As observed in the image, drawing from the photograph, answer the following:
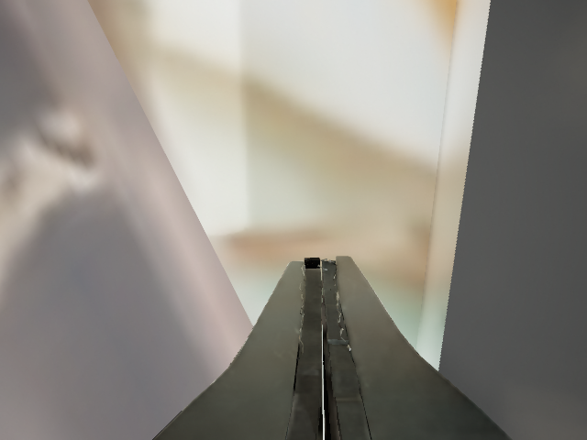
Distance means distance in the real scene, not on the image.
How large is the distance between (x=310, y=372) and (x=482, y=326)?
0.074 feet

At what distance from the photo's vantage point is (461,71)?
0.08m

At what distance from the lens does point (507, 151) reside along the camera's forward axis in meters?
0.06

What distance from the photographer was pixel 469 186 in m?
0.06

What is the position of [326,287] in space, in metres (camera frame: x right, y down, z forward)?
(0.005, 0.010, 0.085)

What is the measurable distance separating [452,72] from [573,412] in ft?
0.17

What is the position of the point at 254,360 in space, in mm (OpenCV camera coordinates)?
(-4, 16, 66)

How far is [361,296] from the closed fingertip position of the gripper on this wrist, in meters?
0.02

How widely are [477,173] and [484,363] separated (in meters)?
0.03

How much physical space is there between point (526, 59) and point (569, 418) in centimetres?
4.6

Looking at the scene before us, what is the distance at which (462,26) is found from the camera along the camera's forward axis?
0.08m

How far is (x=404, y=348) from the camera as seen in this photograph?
66mm

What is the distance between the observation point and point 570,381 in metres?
0.07

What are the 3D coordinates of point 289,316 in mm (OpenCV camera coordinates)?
(-1, 13, 77)

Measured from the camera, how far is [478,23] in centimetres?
6.2

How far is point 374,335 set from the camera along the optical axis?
0.228ft

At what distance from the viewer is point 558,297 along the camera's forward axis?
0.218 feet

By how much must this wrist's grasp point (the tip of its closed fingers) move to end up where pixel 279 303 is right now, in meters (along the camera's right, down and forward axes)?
(-0.007, 0.000, -0.021)

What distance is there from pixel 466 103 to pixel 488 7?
14mm

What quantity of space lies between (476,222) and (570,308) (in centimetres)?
1.5
